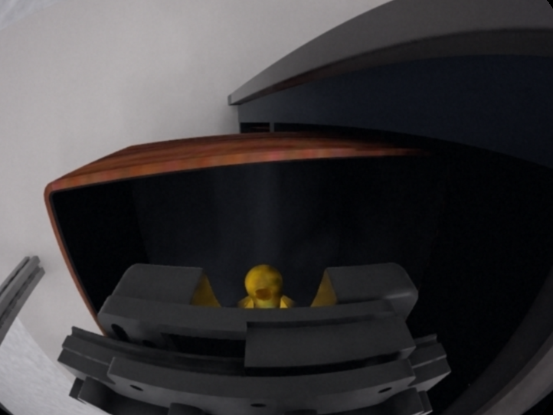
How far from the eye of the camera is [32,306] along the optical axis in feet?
0.939

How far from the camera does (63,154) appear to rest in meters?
0.250

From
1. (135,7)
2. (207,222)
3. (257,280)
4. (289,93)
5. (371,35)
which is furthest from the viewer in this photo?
(135,7)

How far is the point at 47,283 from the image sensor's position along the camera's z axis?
29.2cm

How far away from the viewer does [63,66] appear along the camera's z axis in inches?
8.00

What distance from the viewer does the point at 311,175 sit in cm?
20.7

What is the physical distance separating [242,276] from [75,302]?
15.85 inches

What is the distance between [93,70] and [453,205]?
1.766ft

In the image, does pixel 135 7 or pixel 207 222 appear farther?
pixel 135 7

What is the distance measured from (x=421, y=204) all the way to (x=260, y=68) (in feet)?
0.978

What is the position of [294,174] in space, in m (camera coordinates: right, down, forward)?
(0.015, -0.028, 0.202)

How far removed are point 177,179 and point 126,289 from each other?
5.57 inches

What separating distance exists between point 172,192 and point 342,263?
183mm

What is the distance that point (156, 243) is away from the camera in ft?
0.590

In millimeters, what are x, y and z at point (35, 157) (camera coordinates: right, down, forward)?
(-380, -78, 229)

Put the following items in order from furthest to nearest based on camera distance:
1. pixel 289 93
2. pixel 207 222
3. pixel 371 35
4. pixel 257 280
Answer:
pixel 207 222
pixel 289 93
pixel 257 280
pixel 371 35

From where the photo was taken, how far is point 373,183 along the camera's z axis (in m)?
0.184

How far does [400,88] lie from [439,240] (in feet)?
1.004

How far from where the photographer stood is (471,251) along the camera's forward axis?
0.767ft

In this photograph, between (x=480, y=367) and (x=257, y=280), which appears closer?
(x=257, y=280)

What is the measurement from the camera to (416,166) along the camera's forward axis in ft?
0.455

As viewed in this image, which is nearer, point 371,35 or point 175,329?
point 175,329

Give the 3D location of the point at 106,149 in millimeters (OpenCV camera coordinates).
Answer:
(-247, -84, 277)
